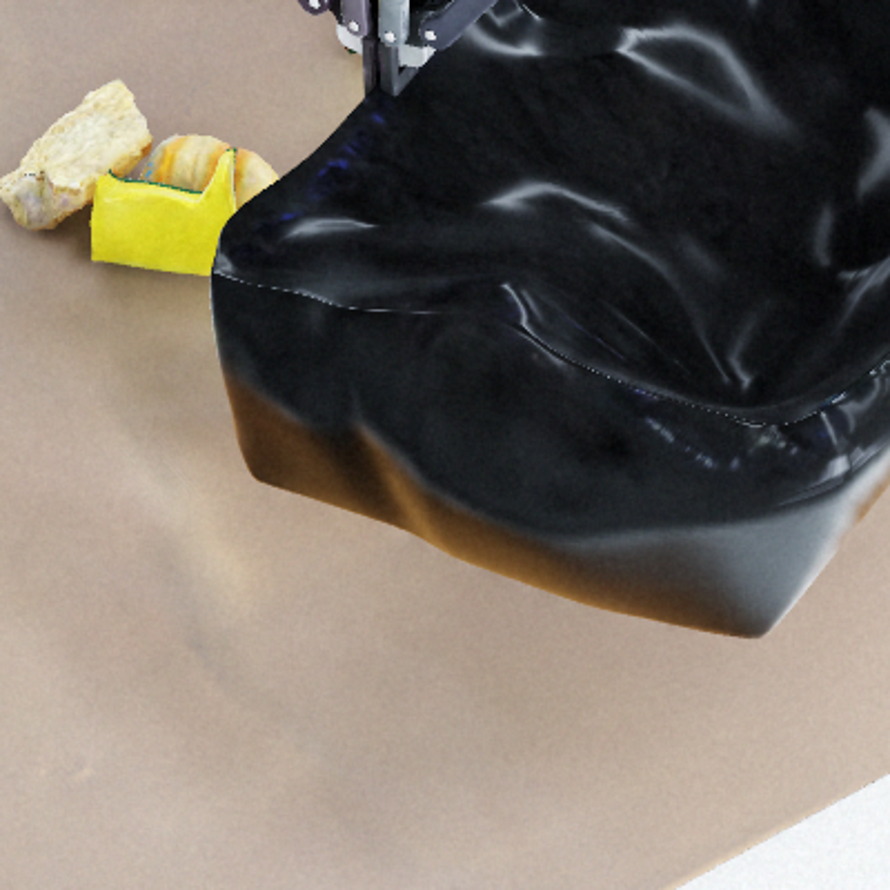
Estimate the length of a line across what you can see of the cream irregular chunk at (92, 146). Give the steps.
Actual size ≈ 8.4 cm
Edge pixels: (13, 215), (137, 108)
Size in pixels = sqrt((137 - 13)^2 + (215 - 108)^2) = 164 px
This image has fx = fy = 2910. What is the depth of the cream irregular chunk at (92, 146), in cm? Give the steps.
Distance = focal length * actual size / size in pixels = 2910 * 8.4 / 164 = 149.0 cm
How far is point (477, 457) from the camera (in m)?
1.033
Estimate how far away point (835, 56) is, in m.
1.248
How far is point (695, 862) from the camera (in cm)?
112.6
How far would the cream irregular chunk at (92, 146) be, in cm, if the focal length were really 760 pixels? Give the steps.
Distance = focal length * actual size / size in pixels = 760 * 8.4 / 164 = 38.9 cm
